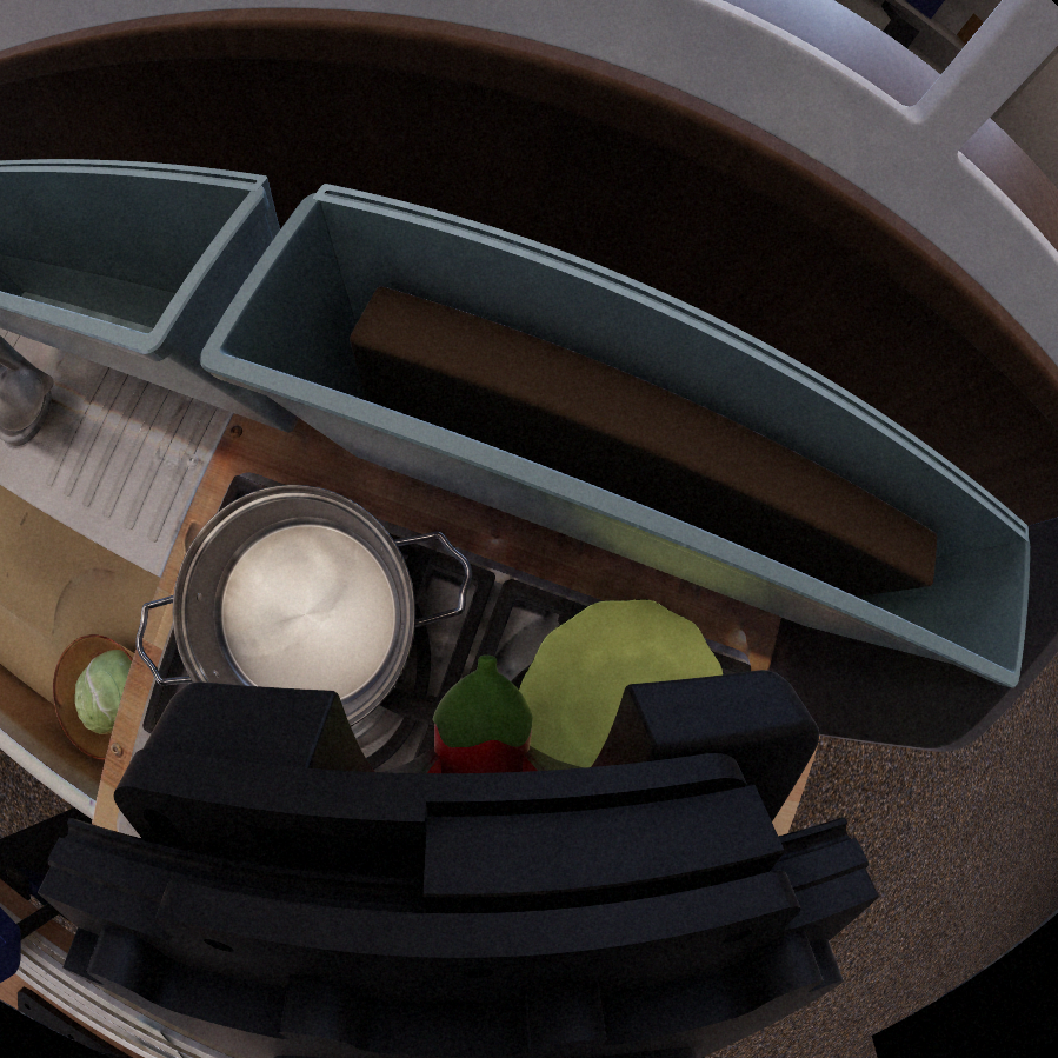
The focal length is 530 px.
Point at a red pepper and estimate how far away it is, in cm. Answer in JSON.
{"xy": [491, 713], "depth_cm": 12.6}
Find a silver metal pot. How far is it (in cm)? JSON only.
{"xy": [341, 585], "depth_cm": 22.0}
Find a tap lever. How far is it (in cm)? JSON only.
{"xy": [6, 393], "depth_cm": 19.3}
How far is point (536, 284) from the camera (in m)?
0.115
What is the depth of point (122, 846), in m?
0.037
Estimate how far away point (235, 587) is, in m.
0.214
